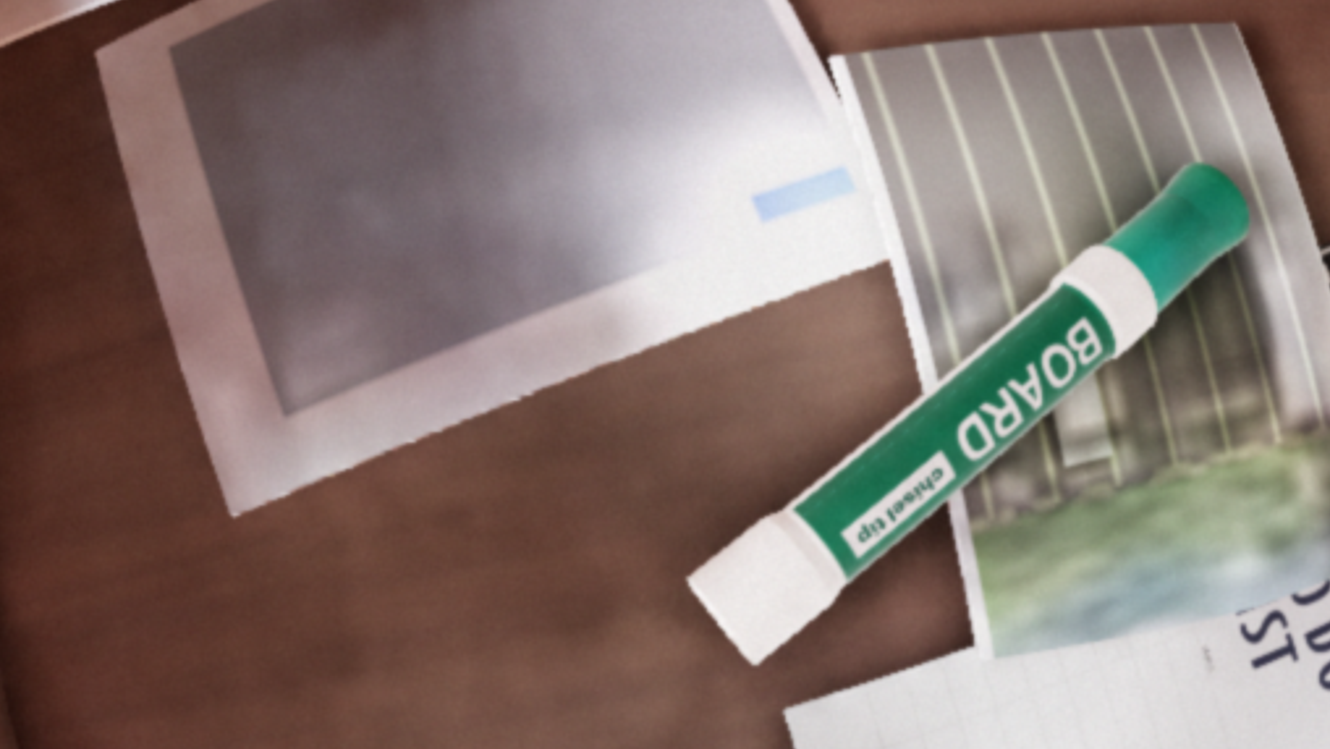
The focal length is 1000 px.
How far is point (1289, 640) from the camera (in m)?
0.158
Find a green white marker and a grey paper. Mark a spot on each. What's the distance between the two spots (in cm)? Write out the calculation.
Green white marker: pixel (1093, 328), depth ~ 14.8 cm
Grey paper: pixel (668, 127), depth ~ 16.7 cm
Difference across the image ~ 7.9 cm
Depth difference = 16.7 - 14.8 = 1.9 cm
Total distance = sqrt(difference across the image**2 + depth difference**2) = sqrt(7.9**2 + 1.9**2) = 8.1 cm
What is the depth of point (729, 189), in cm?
16.7
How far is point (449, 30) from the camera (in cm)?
16.8
